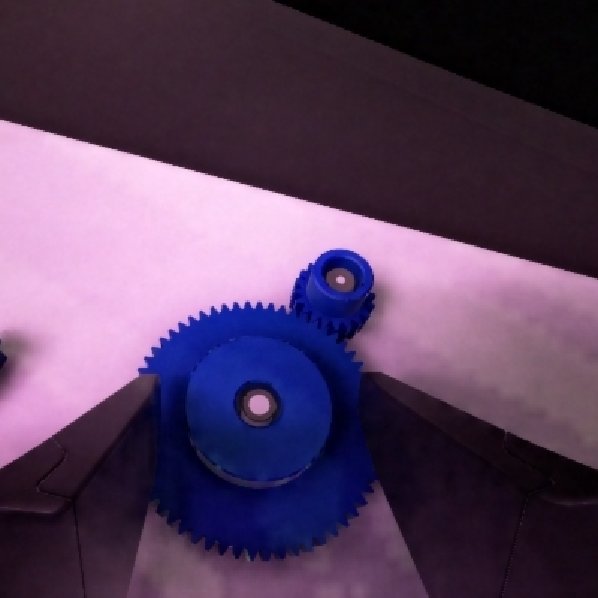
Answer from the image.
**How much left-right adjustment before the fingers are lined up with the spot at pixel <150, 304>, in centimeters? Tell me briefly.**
Around 2.9 cm to the left.

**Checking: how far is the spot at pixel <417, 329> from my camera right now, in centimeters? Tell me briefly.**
Approximately 14.2 cm.

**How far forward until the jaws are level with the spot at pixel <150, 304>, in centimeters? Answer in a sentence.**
That'd be 3.8 cm.

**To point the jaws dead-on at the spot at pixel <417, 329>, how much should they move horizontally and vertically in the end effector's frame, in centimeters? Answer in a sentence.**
Move the gripper 4.8 cm to the right and 0.2 cm up.

